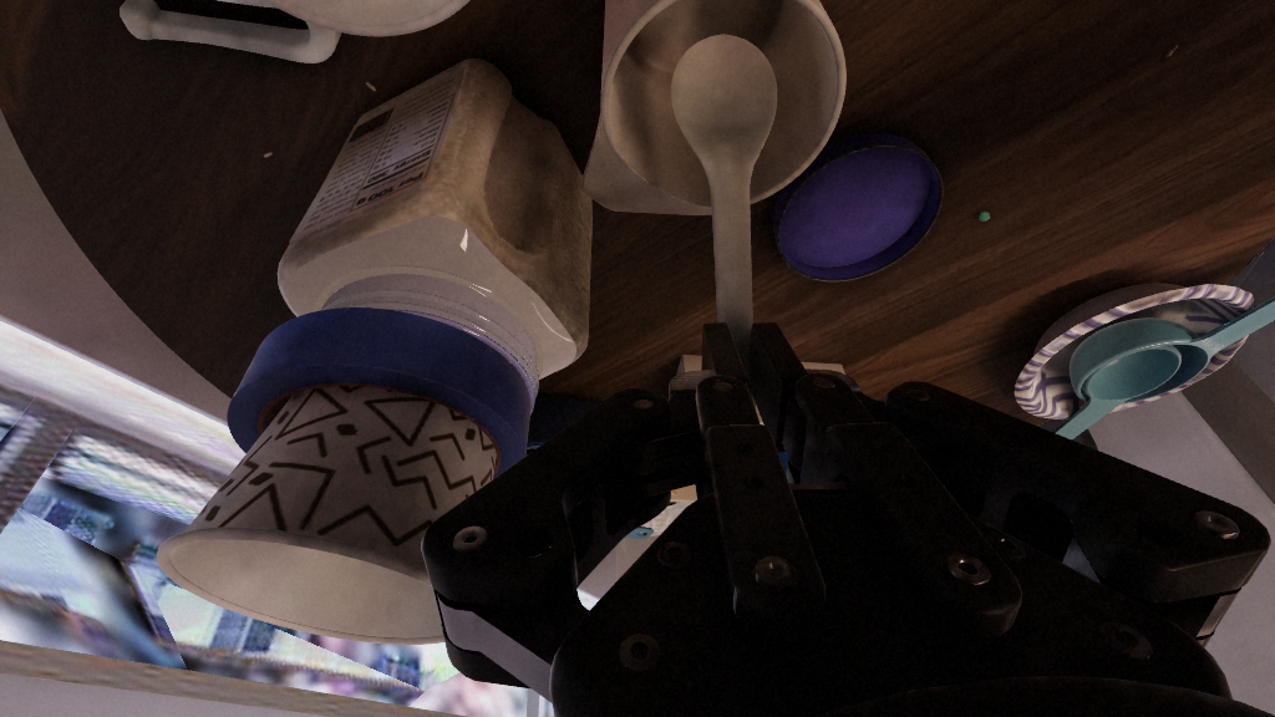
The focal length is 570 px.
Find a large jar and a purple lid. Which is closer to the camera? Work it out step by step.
Large jar: pixel (461, 240), depth ≈ 19.7 cm
Purple lid: pixel (853, 199), depth ≈ 33.3 cm
Comparison: 19.7 < 33.3
Closer to the camera: large jar
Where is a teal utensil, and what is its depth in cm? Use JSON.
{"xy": [1105, 395], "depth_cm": 44.1}
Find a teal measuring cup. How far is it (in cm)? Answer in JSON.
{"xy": [1146, 335], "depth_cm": 39.5}
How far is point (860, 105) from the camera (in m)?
0.293
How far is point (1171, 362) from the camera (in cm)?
41.5
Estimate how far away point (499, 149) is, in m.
0.255
